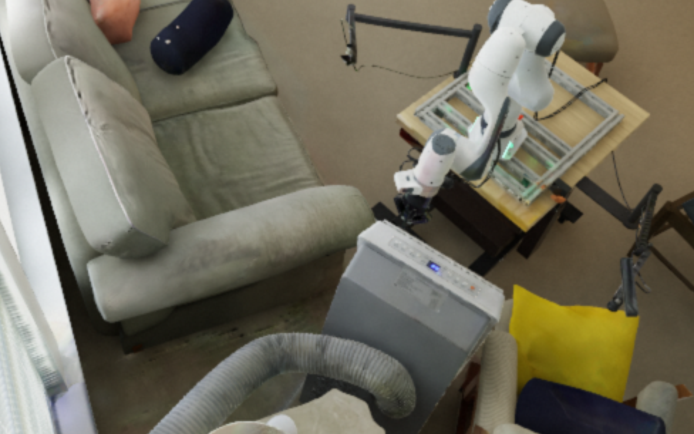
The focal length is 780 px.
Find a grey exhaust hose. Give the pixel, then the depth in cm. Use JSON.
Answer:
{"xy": [394, 396], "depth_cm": 238.7}

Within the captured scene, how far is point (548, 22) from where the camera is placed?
80.58 inches

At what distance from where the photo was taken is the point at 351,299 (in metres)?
2.423

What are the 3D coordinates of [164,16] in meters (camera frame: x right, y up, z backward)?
(-0.790, 0.867, -3.333)

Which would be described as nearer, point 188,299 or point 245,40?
point 188,299

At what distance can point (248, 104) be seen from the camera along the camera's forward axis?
124.56 inches

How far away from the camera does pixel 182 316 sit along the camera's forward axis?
2.940 m

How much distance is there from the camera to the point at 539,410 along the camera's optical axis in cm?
239.3

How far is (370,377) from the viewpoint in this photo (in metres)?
2.369

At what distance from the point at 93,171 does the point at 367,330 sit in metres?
0.981

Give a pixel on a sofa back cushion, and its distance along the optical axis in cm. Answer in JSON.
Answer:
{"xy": [137, 214], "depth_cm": 230.8}

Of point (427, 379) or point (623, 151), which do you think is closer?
point (427, 379)

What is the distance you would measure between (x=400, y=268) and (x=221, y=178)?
893 millimetres

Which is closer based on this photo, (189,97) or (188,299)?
(188,299)

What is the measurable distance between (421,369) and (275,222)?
2.179ft

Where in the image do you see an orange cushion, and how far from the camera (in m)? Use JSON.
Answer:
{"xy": [120, 9], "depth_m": 3.153}

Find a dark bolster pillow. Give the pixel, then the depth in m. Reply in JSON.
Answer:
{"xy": [194, 36], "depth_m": 3.123}

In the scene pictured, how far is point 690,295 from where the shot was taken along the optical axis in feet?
11.327

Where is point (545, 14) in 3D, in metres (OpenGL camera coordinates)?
(0.530, 0.539, -2.060)

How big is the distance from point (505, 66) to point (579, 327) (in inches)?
39.71

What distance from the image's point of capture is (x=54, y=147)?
8.055 ft
